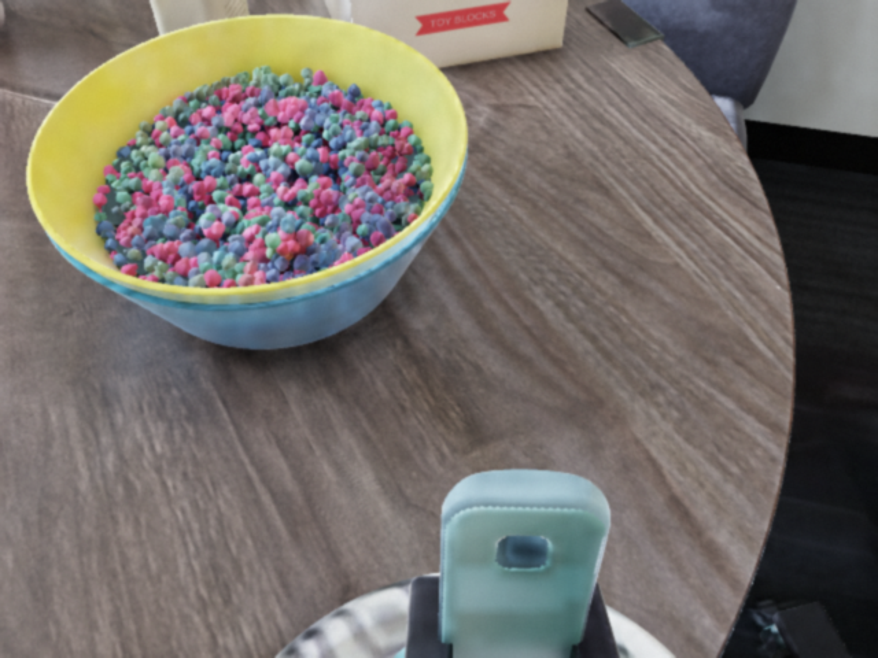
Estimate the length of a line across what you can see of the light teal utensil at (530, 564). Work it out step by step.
True span ≈ 2.1 cm
Opposite edges: (440, 562), (599, 566)
Span in the image = √((599 - 440)² + (566 - 562)²) = 159 px
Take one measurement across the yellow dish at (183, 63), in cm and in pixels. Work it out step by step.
True span ≈ 17.5 cm
Opposite edges: (27, 191), (466, 128)
Span in the image = √((466 - 27)² + (191 - 128)²) = 443 px
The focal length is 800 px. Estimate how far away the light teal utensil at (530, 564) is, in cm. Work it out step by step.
Depth = focal length × true span / span in the image = 800 × 2.1 / 159 = 10.6 cm
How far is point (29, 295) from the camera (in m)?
0.37
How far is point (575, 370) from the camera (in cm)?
34.4
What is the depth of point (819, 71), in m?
1.78
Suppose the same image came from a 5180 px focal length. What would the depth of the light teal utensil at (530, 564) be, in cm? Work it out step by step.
Depth = focal length × true span / span in the image = 5180 × 2.1 / 159 = 68.4 cm
